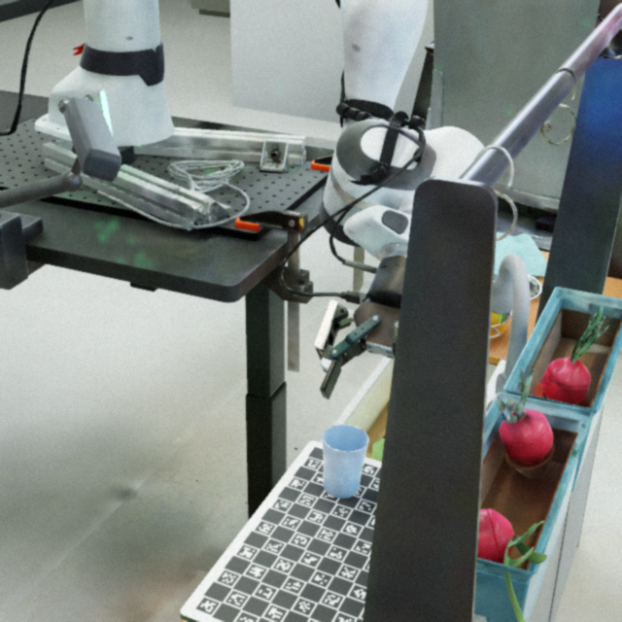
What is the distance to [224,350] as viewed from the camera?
8.414ft

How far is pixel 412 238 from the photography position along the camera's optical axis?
0.62m

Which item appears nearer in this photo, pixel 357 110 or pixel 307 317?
pixel 357 110

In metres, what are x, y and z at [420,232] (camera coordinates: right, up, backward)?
(0.068, 0.048, -0.617)

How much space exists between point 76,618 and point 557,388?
1.05m

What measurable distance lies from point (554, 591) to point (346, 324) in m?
0.71

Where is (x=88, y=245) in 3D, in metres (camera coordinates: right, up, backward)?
(-0.307, 0.091, -1.377)

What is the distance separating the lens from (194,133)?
1650mm

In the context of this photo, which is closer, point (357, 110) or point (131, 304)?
point (357, 110)

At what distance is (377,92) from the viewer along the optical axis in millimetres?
1260

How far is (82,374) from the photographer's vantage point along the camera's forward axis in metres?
2.45

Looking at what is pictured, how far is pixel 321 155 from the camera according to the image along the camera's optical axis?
1681 millimetres

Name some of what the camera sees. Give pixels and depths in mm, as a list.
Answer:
- light blue cup (341, 442): 1078 mm
- red radish (520, 427): 962 mm

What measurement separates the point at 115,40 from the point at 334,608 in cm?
91.7

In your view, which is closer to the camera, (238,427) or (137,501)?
(137,501)

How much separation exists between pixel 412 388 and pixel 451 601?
0.590ft

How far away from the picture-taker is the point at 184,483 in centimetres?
207.4

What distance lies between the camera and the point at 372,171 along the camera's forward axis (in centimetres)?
109.8
